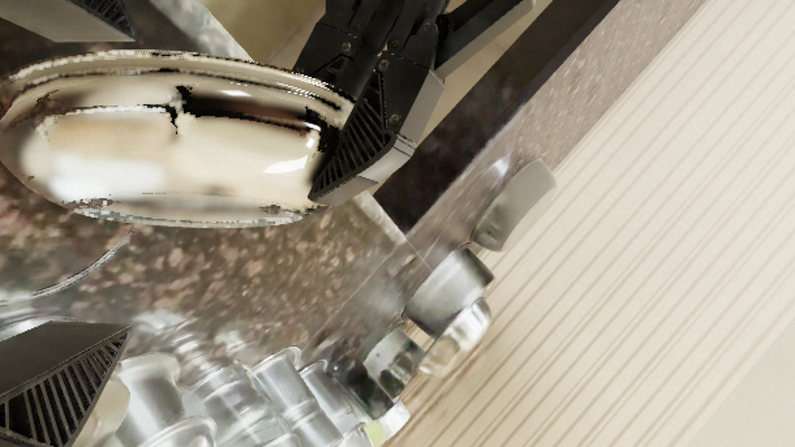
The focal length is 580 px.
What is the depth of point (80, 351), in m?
0.15
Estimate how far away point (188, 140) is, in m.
0.21
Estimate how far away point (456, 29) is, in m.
0.25
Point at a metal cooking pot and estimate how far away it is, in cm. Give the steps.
Pixel: (438, 297)
Opposite edges: (412, 321), (483, 262)
Size in the image = √((483 − 412)² + (321 − 262)²) = 92 px
True size ≈ 21.4 cm
Distance from the camera = focal length × true size ÷ size in the image = 580 × 21.4 ÷ 92 = 134.9 cm
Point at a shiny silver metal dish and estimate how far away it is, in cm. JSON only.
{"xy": [142, 151], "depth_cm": 21.7}
